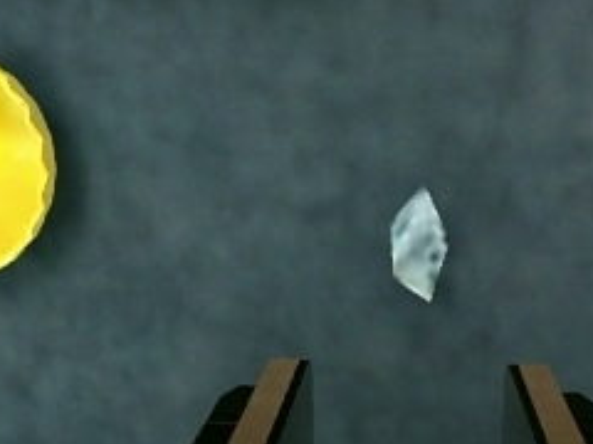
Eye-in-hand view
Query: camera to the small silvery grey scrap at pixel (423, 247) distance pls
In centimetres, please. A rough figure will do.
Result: approximately 21 centimetres
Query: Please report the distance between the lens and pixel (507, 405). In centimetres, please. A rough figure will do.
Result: approximately 15 centimetres
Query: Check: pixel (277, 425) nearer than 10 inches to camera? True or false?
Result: true
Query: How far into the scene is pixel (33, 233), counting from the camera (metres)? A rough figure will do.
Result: approximately 0.20 metres
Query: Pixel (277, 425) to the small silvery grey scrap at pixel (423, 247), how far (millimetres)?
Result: approximately 93 millimetres
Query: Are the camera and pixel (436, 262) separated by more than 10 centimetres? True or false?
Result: true
